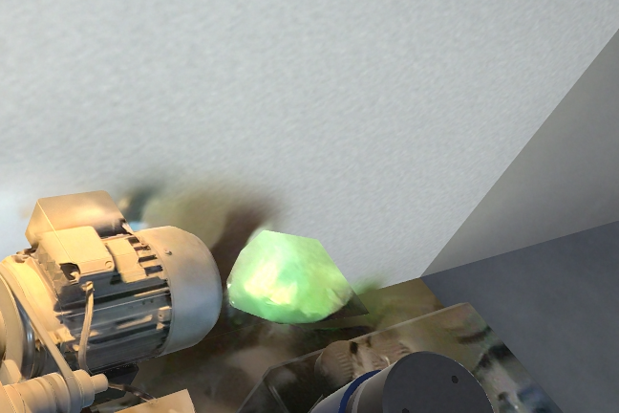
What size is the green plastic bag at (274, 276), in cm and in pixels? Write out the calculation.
True span ~ 26.0 cm
Edge pixels: (231, 269), (354, 291)
Span in the image = sqrt((354 - 231)**2 + (291 - 269)**2) = 125 px
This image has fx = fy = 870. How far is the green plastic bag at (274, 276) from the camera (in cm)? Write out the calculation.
Distance from the camera = focal length * true span / span in the image = 870 * 26.0 / 125 = 181.0 cm
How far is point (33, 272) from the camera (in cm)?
108.7
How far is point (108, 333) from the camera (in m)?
1.127
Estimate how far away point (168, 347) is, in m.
1.210
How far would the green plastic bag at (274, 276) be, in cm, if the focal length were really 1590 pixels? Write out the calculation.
Distance from the camera = focal length * true span / span in the image = 1590 * 26.0 / 125 = 330.7 cm
